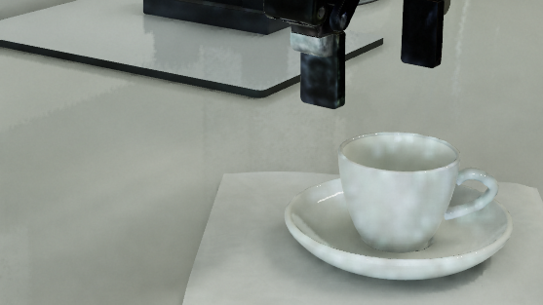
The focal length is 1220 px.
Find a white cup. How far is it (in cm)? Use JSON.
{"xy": [380, 187], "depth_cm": 60.0}
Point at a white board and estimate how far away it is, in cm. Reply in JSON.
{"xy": [131, 31], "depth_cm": 103.9}
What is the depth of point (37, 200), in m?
0.689
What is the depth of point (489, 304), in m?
0.581
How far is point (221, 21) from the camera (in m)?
1.062
